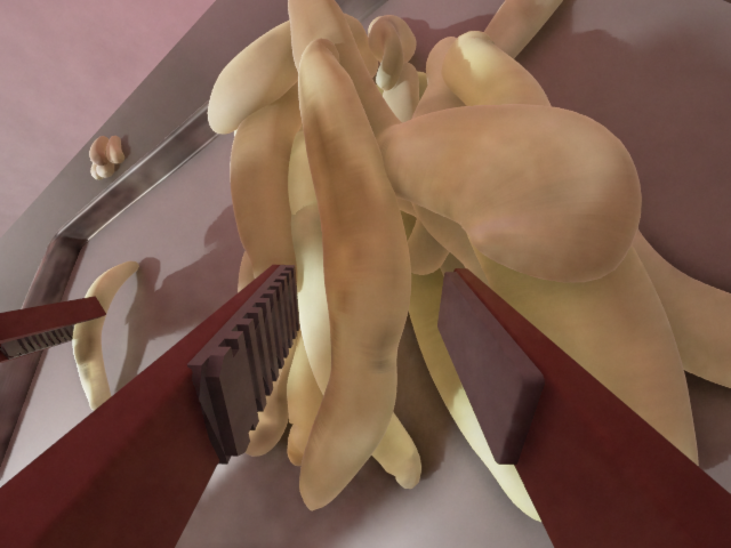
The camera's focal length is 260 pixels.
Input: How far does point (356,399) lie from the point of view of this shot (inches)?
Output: 3.1
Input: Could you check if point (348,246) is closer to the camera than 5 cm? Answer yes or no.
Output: no
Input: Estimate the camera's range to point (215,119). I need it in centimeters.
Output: 11.9
